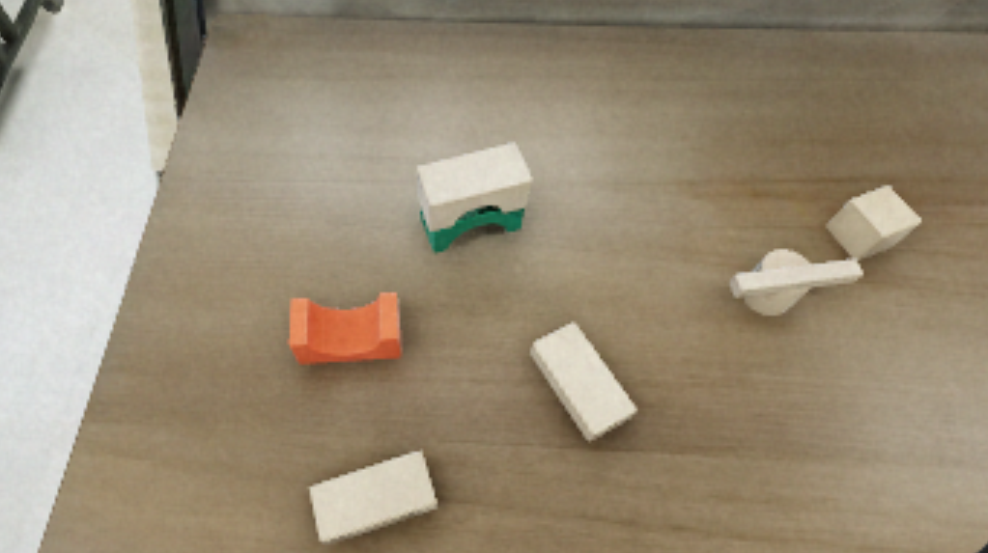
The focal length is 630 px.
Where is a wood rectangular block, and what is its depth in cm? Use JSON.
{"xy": [586, 395], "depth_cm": 34.1}
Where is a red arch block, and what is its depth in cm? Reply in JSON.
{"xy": [369, 334], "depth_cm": 36.0}
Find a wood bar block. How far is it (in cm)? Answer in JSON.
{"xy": [748, 282], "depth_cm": 34.5}
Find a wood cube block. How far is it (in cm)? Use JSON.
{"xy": [879, 221], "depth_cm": 37.7}
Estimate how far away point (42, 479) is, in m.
1.021
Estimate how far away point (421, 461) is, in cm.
32.4
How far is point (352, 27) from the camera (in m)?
0.509
